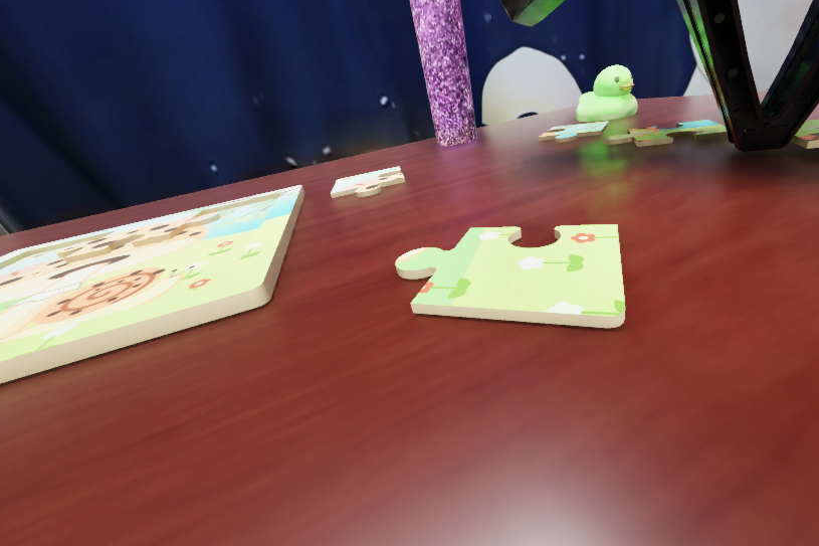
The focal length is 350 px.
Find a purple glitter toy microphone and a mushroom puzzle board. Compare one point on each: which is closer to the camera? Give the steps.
Purple glitter toy microphone: pixel (454, 119), depth ≈ 27.7 cm
Mushroom puzzle board: pixel (60, 323), depth ≈ 9.3 cm
Depths: 9.3 < 27.7
Closer to the camera: mushroom puzzle board
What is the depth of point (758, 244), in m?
0.076
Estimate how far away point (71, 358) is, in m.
0.079
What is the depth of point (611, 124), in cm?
25.5
